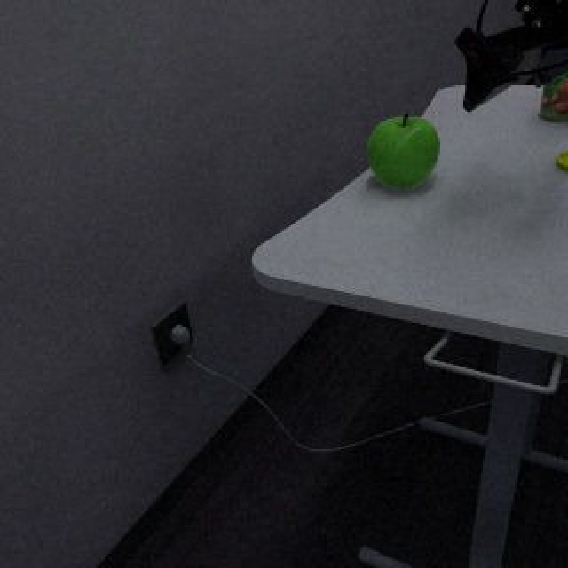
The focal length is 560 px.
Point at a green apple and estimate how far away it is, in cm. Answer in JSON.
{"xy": [403, 155], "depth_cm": 60.2}
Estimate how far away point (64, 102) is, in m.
0.716
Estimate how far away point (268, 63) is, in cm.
107.4
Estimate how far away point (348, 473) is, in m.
1.125
